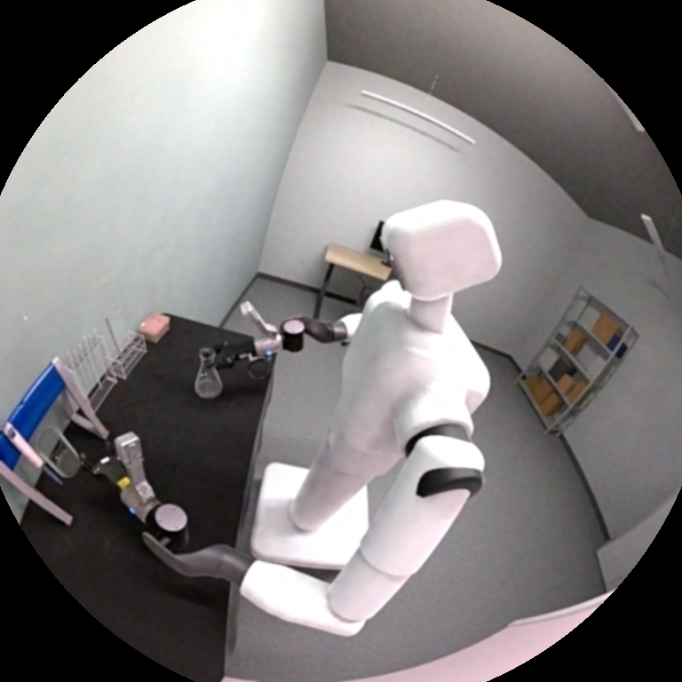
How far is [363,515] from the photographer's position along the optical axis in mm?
1004

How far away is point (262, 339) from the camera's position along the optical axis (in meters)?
0.687

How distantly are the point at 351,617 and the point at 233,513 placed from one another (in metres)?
0.402

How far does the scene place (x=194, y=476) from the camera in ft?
1.711

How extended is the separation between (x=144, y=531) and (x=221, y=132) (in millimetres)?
1529

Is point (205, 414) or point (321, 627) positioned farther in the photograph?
point (205, 414)

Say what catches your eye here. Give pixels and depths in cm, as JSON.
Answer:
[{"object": "clear glass beaker", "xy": [73, 451], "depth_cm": 34.9}, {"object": "pink pipette tip box", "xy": [156, 324], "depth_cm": 82.2}, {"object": "erlenmeyer flask", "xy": [207, 384], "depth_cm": 65.7}, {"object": "low test tube rack", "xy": [136, 353], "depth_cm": 70.0}]

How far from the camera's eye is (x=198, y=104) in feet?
1.829

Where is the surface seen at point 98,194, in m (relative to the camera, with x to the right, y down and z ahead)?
(-0.637, -0.385, 0.368)

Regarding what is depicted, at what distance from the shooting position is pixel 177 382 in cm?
73.1

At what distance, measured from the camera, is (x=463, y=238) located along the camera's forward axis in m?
0.255

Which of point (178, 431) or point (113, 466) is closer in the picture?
point (113, 466)

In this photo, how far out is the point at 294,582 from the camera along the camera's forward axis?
25.5 cm

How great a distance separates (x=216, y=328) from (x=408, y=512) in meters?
1.036

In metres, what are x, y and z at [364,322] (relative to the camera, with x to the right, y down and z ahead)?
(0.043, -0.033, 0.461)

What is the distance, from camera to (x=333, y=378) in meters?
2.140

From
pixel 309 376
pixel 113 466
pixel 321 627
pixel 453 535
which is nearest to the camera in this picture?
pixel 321 627

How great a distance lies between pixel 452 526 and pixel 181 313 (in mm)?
2140
